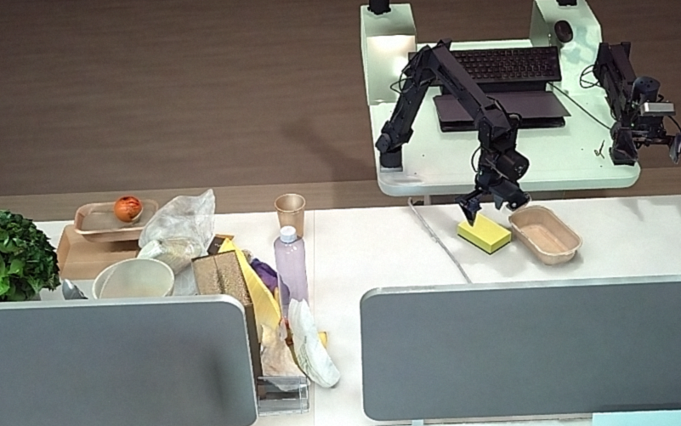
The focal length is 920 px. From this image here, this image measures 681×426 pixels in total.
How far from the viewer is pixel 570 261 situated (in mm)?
2116

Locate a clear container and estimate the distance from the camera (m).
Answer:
(280, 400), 1.732 m

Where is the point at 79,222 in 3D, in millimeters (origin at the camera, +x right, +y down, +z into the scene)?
(-614, 22, 2151)

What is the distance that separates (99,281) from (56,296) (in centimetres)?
29.6

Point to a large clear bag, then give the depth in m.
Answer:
[187,224], 2.016 m

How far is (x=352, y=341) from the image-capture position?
6.342 ft

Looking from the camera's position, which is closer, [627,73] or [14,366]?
[14,366]

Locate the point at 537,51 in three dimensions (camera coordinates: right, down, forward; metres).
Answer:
(0.579, -0.473, 2.734)

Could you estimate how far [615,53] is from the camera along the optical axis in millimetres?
2467

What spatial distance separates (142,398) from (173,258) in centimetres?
37.8

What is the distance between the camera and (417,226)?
88.25 inches

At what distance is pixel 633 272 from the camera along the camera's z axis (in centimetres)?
207.8

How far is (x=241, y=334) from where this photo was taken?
62.43 inches

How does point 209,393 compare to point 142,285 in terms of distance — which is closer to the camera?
point 209,393

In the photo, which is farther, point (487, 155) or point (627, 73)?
point (627, 73)

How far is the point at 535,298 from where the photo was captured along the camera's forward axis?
5.095 ft

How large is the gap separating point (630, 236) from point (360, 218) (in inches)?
25.33

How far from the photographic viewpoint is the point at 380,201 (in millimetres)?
3588

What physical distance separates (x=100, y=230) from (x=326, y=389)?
69.0 centimetres
